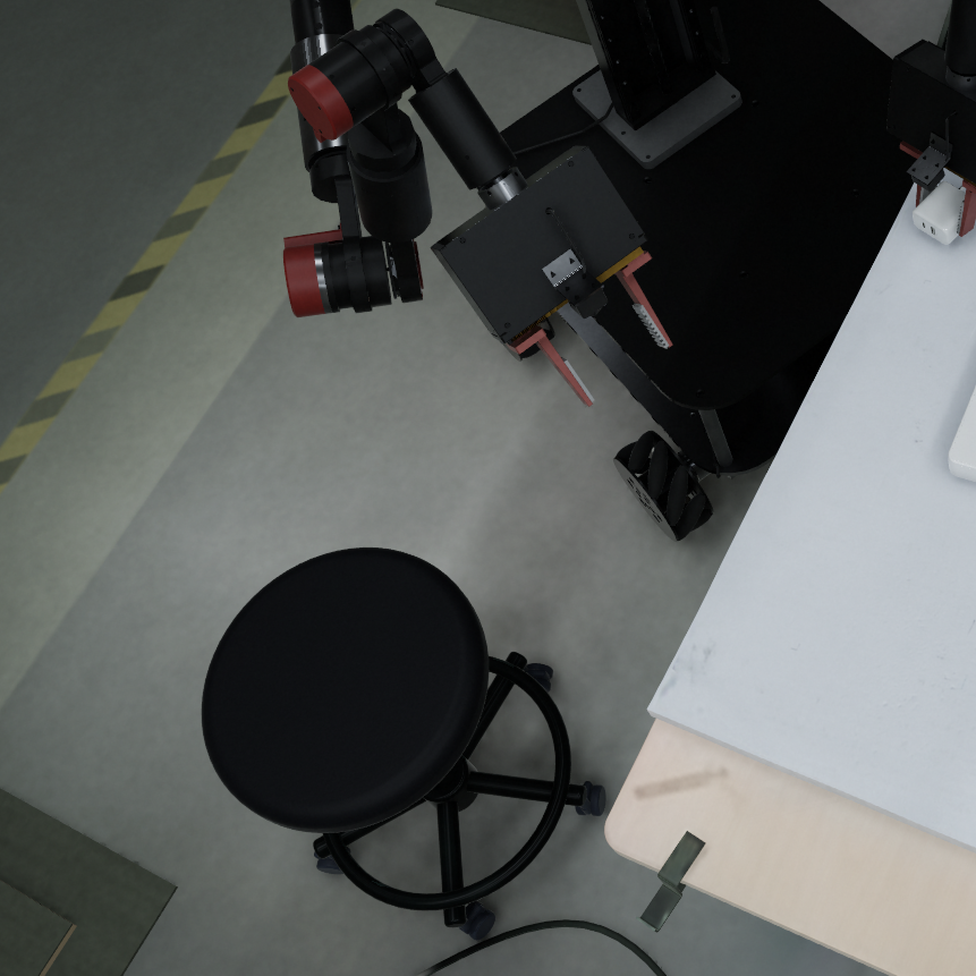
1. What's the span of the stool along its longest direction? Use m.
0.48 m
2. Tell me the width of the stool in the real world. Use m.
0.26 m
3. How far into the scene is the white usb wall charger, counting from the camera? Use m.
1.58 m
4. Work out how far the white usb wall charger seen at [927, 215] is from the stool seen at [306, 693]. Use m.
0.83 m
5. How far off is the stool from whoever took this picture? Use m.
1.70 m
